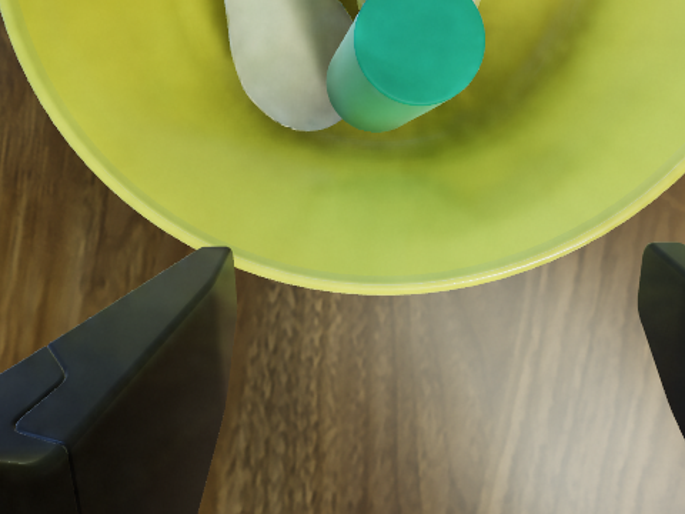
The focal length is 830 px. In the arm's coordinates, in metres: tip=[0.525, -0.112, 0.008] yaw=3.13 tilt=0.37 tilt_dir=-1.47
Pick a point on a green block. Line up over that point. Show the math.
Green block: pixel (393, 59)
Spot straight below the gripper: (417, 226)
Offset right in the picture ≈ -0.004 m
Offset up in the picture ≈ 0.037 m
Picture right, in the arm's axes = (cos(yaw), sin(yaw)) = (cos(3.13), sin(3.13)) = (-1.000, 0.012)
Picture up, in the arm's axes = (-sin(yaw), cos(yaw)) = (-0.012, -1.000)
Move = offset right * picture right + offset up * picture up = -0.004 * (-1.000, 0.012) + 0.037 * (-0.012, -1.000) = (0.004, -0.037) m
Goal = tip + move = (0.525, -0.112) + (0.004, -0.037) = (0.529, -0.149) m
Length of the move = sqrt(0.004^2 + (-0.037)^2) = 0.037 m
Lined up before the move (within 0.02 m)? 0.037 >= 0.02, so no
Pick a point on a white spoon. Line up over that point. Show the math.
White spoon: pixel (276, 2)
Spot straight below the gripper: (417, 226)
Offset right in the picture ≈ -0.036 m
Offset up in the picture ≈ 0.059 m
Picture right, in the arm's axes = (cos(yaw), sin(yaw)) = (cos(3.13), sin(3.13)) = (-1.000, 0.012)
Picture up, in the arm's axes = (-sin(yaw), cos(yaw)) = (-0.012, -1.000)
Move = offset right * picture right + offset up * picture up = -0.036 * (-1.000, 0.012) + 0.059 * (-0.012, -1.000) = (0.035, -0.059) m
Goal = tip + move = (0.525, -0.112) + (0.035, -0.059) = (0.560, -0.171) m
Length of the move = sqrt(0.035^2 + (-0.059)^2) = 0.069 m
Lined up before the move (within 0.02 m)? 0.069 >= 0.02, so no
